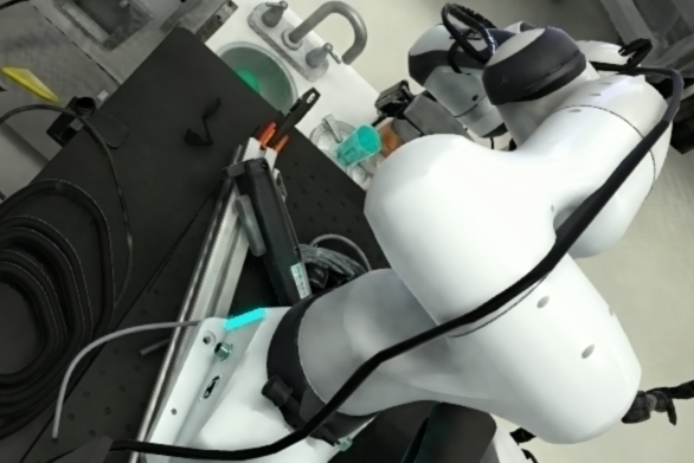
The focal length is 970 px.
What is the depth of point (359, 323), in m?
0.78
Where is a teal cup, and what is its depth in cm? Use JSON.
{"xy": [370, 141], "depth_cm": 156.3}
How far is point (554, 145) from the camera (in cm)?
78.4
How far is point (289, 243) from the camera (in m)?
1.03
